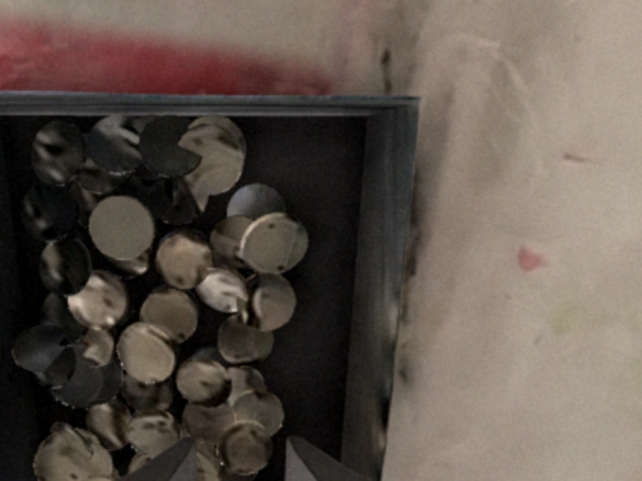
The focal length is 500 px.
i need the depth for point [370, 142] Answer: 109 millimetres.
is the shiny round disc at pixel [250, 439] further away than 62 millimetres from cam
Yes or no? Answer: Yes.
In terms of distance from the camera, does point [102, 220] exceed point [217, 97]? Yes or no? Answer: Yes.
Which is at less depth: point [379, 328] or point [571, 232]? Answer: Point [379, 328].
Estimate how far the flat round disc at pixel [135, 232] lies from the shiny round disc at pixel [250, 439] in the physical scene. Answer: 57 millimetres.
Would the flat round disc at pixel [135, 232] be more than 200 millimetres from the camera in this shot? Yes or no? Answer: No.
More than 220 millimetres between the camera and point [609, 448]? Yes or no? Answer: No.
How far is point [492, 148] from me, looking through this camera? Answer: 120 millimetres.
